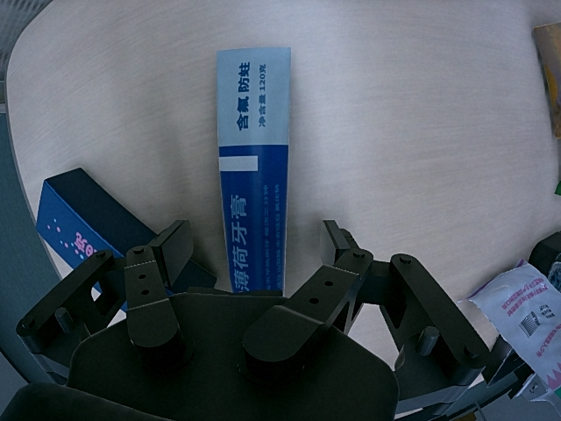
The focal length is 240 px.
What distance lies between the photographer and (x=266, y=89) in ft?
0.41

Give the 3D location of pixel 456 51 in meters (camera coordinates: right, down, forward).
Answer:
(0.128, -0.116, 0.118)

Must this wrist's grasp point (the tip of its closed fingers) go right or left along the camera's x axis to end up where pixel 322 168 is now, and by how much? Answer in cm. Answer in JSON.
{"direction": "right", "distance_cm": 4.1}

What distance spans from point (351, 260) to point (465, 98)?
0.15m

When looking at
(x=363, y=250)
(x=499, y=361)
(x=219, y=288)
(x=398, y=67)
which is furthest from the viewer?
(x=499, y=361)

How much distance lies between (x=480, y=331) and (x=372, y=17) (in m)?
0.36

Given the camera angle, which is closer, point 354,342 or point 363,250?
point 354,342

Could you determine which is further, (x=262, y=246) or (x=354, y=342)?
(x=262, y=246)

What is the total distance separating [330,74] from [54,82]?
21.9 cm

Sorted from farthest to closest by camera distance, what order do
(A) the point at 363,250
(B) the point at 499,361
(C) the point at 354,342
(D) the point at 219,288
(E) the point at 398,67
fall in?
(B) the point at 499,361, (D) the point at 219,288, (E) the point at 398,67, (A) the point at 363,250, (C) the point at 354,342

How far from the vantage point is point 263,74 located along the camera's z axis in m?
0.12

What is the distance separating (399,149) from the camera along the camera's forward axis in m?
0.14

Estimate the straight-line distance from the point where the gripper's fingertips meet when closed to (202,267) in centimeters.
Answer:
6.2

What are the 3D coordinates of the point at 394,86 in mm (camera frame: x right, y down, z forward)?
(73, -79, 131)

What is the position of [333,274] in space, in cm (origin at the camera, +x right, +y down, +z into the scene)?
(1.6, 1.9, 7.1)

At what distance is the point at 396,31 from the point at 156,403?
204 mm

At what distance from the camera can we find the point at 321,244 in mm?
135

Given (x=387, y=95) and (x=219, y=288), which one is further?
(x=219, y=288)

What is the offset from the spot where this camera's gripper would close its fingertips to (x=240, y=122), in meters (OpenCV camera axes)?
(-0.007, -0.062, -0.013)

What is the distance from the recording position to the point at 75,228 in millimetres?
117

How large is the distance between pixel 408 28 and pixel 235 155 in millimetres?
144

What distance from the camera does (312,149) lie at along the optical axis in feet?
0.48

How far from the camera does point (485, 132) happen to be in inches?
5.41

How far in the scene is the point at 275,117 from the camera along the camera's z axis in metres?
0.13

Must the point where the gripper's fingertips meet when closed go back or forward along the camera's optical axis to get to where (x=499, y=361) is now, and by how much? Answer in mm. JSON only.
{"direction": "forward", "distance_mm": 70}

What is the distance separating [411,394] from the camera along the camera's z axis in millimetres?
40

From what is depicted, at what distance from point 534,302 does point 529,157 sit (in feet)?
0.45
